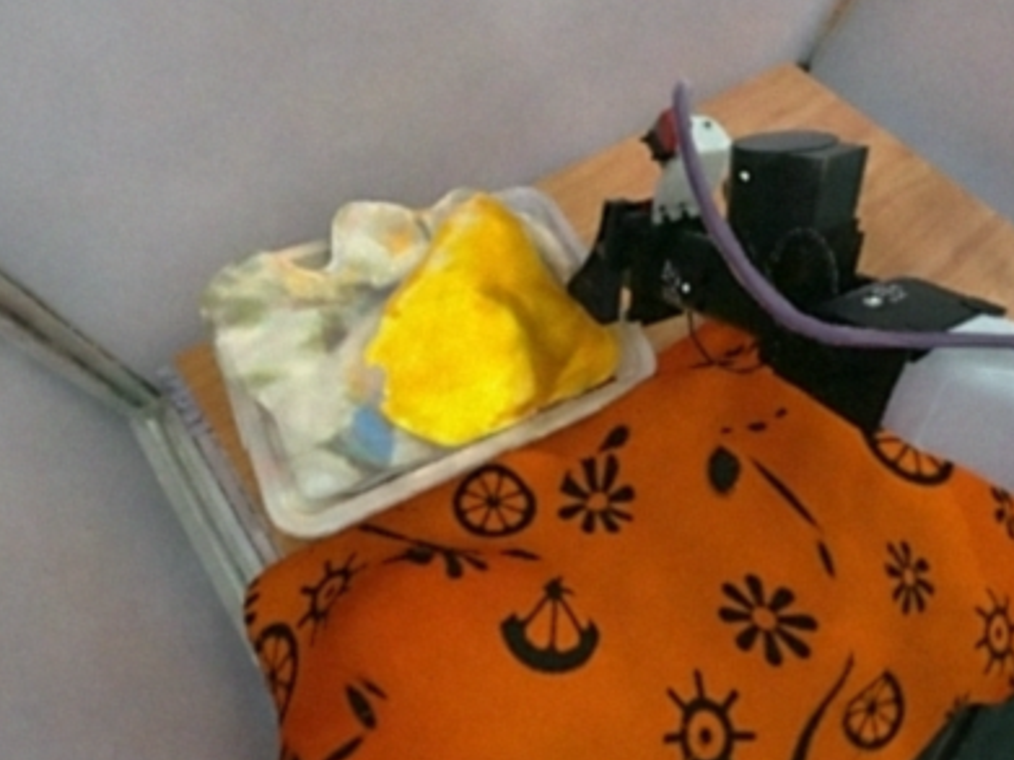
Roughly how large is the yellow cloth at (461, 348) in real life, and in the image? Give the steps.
Actual size ≈ 18.7 cm
Edges: (383, 412), (547, 280)
Apparent size = √((547 − 383)² + (412 − 280)²) = 211 px
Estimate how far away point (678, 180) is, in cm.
35.9
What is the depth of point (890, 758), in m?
0.321
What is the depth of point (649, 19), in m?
0.623
